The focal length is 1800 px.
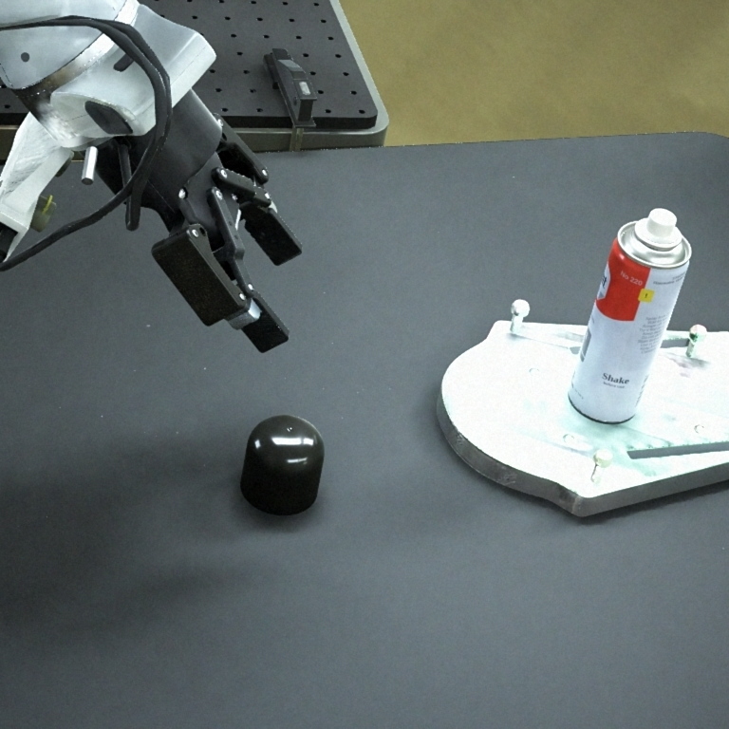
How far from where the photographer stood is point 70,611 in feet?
3.569

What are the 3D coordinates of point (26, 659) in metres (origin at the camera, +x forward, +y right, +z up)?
(1.055, -0.199, -0.173)

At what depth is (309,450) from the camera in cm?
115.9

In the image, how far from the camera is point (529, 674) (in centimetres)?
110.9

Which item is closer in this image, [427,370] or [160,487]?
[160,487]

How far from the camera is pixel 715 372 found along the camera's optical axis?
133.5 centimetres

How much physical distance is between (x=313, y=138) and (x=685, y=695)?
2.043 feet

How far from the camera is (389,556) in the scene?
116.6 centimetres

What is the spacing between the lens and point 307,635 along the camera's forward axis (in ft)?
3.622

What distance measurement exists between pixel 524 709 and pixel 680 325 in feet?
1.403

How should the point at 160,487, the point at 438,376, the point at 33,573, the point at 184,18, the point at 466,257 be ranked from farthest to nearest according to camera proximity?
the point at 184,18 > the point at 466,257 > the point at 438,376 > the point at 160,487 > the point at 33,573

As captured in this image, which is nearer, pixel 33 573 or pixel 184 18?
pixel 33 573

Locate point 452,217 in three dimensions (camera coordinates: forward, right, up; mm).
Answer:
(1468, 72, 120)

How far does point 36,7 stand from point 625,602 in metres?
0.530

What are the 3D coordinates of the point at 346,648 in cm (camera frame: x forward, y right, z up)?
(110.1, -1.1, -17.4)

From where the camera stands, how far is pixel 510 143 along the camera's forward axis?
1568mm

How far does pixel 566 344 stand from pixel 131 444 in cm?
33.8

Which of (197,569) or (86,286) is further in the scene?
(86,286)

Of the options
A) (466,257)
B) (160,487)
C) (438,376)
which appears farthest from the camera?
(466,257)

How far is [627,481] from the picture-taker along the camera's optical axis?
1.228m

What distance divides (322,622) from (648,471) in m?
0.269

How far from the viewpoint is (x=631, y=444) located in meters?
1.258

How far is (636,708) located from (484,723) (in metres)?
0.099
